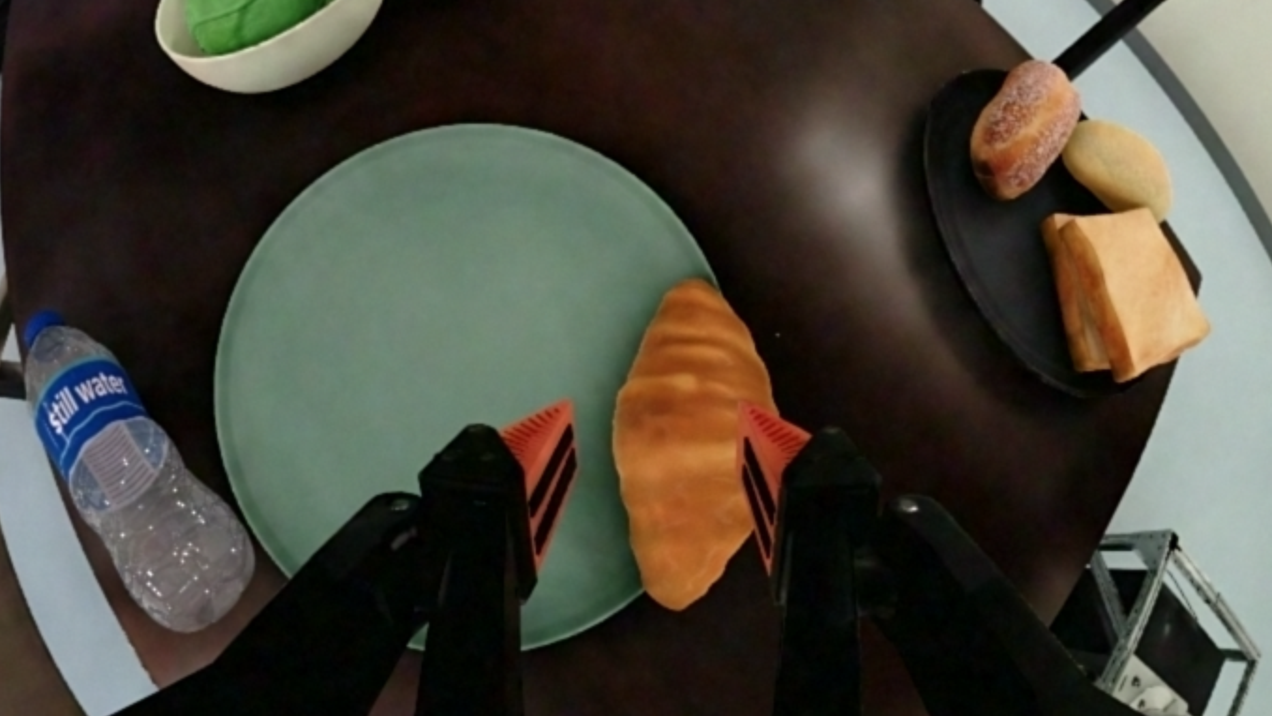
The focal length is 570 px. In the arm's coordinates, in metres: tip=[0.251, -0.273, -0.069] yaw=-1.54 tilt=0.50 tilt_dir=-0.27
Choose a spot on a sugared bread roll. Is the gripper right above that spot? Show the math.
Sugared bread roll: at (1021, 141)
Going straight down, the gripper lands at: (647, 441)
Gap right in the picture ≈ 0.237 m
Gap up in the picture ≈ 0.176 m
Picture right, in the arm's axes = (cos(yaw), sin(yaw)) = (cos(-1.54), sin(-1.54)) = (0.031, -1.000)
Picture up, in the arm's axes = (-sin(yaw), cos(yaw)) = (1.000, 0.031)
Move = gap right * picture right + gap up * picture up = 0.237 * (0.031, -1.000) + 0.176 * (1.000, 0.031) = (0.183, -0.232) m
Target = tip + move = (0.251, -0.273) + (0.183, -0.232) = (0.434, -0.505) m
Distance to move = sqrt(0.183^2 + (-0.232)^2) = 0.295 m
Lined up (within 0.02 m)? 0.295 >= 0.02, so no
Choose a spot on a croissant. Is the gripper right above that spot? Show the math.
Croissant: at (680, 518)
Going straight down, the gripper lands at: (647, 441)
Gap right in the picture ≈ 0.014 m
Gap up in the picture ≈ -0.030 m
Picture right, in the arm's axes = (cos(yaw), sin(yaw)) = (cos(-1.54), sin(-1.54)) = (0.031, -1.000)
Picture up, in the arm's axes = (-sin(yaw), cos(yaw)) = (1.000, 0.031)
Move = gap right * picture right + gap up * picture up = 0.014 * (0.031, -1.000) + (-0.030) * (1.000, 0.031) = (-0.030, -0.015) m
Target = tip + move = (0.251, -0.273) + (-0.030, -0.015) = (0.221, -0.288) m
Distance to move = sqrt((-0.030)^2 + (-0.015)^2) = 0.034 m
Lined up (within 0.02 m)? 0.034 >= 0.02, so no
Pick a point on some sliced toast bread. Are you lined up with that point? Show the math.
Sliced toast bread: at (1141, 280)
Going straight down, the gripper lands at: (647, 441)
Gap right in the picture ≈ 0.336 m
Gap up in the picture ≈ 0.090 m
Picture right, in the arm's axes = (cos(yaw), sin(yaw)) = (cos(-1.54), sin(-1.54)) = (0.031, -1.000)
Picture up, in the arm's axes = (-sin(yaw), cos(yaw)) = (1.000, 0.031)
Move = gap right * picture right + gap up * picture up = 0.336 * (0.031, -1.000) + 0.090 * (1.000, 0.031) = (0.100, -0.333) m
Target = tip + move = (0.251, -0.273) + (0.100, -0.333) = (0.351, -0.606) m
Distance to move = sqrt(0.100^2 + (-0.333)^2) = 0.348 m
Lined up (within 0.02 m)? 0.348 >= 0.02, so no
